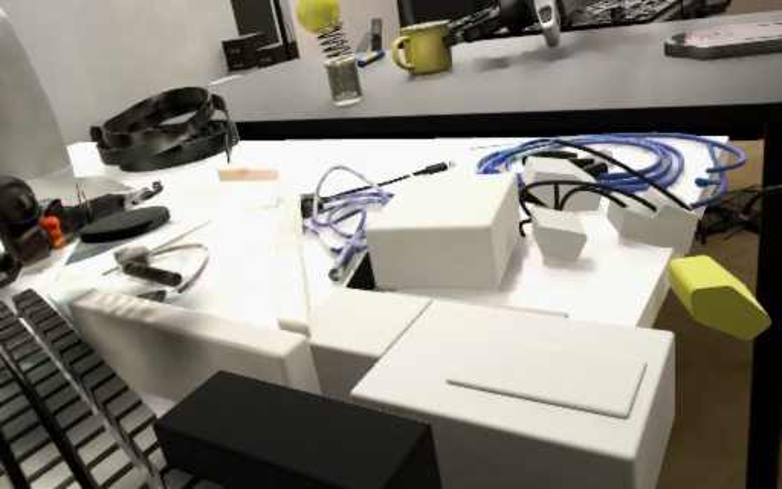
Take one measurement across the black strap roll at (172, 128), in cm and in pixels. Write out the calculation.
True size ≈ 20.2 cm
Edges: (102, 135), (235, 123)
Size in the image = √((235 - 102)² + (135 - 123)²) = 134 px
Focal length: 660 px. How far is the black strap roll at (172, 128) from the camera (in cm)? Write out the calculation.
Distance = focal length × true size / size in the image = 660 × 20.2 / 134 = 99.5 cm
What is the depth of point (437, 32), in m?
1.195
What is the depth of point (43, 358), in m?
0.409
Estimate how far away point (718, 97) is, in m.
0.747
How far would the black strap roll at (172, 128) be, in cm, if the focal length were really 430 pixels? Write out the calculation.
Distance = focal length × true size / size in the image = 430 × 20.2 / 134 = 64.8 cm
